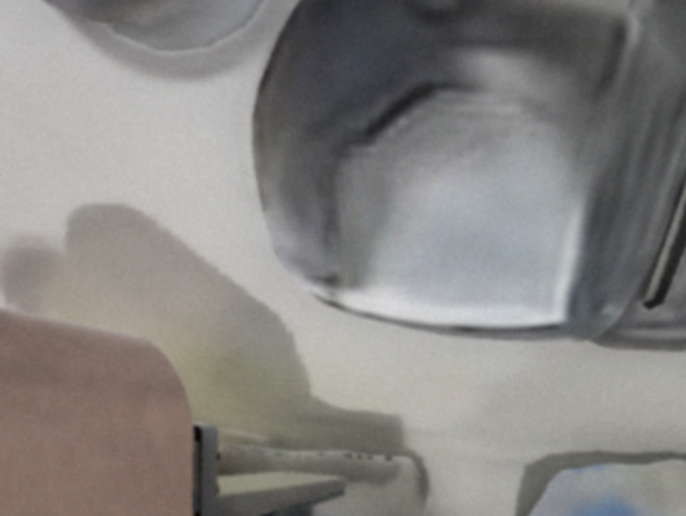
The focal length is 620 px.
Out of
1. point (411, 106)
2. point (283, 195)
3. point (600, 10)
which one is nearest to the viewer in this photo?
point (600, 10)

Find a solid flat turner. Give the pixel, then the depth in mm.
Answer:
[518,69], 98 mm

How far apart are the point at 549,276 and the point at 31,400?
0.352ft

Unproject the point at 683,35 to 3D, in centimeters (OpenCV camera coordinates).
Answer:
(5.6, -3.8, 8.7)

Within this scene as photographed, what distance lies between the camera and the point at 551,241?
125 millimetres

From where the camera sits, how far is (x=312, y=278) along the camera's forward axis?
0.156m

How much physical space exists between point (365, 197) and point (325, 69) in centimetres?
3.0

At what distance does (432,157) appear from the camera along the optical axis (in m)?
0.116

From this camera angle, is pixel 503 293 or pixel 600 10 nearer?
pixel 600 10

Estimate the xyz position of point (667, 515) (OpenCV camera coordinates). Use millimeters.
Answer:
(124, 102, 203)

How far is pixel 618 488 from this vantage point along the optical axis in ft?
0.705

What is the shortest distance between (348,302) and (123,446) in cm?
7.4

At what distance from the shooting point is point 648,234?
0.395 feet

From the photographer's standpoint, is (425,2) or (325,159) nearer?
(425,2)

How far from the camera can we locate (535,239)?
0.125m

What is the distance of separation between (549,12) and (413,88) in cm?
2.8

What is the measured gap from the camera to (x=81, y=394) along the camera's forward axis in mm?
98

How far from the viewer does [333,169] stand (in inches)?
4.90
